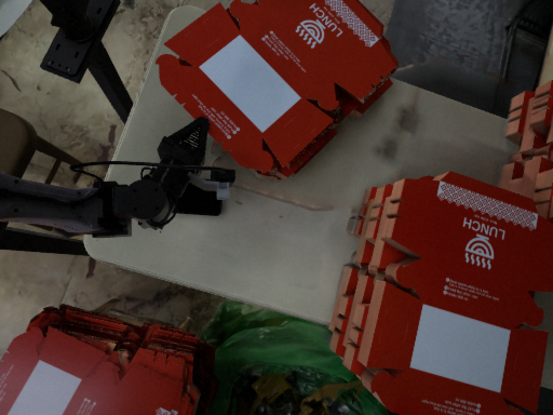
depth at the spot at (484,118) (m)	0.945
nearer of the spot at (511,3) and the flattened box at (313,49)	flattened box at (313,49)
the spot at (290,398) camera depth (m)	1.155
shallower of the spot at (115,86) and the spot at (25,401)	spot at (25,401)
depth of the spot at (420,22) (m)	1.801
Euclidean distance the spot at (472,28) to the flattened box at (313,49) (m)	1.504
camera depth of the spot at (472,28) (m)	1.836
